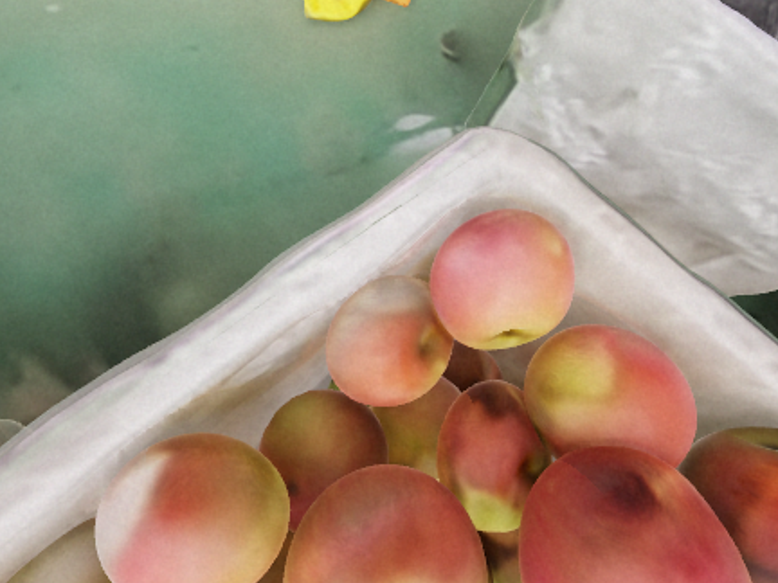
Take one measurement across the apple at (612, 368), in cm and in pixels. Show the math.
Real size ≈ 5.6 cm
Edges: (607, 446), (616, 327)
Apparent size = √((616 − 607)² + (446 − 327)²) = 119 px
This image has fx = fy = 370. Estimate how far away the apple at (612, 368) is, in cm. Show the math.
Depth = focal length × real size / apparent size = 370 × 5.6 / 119 = 17.4 cm
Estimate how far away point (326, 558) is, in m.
0.126
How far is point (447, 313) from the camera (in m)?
0.183
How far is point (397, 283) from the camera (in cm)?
19.7
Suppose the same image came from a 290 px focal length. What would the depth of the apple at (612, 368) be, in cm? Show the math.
Depth = focal length × real size / apparent size = 290 × 5.6 / 119 = 13.6 cm
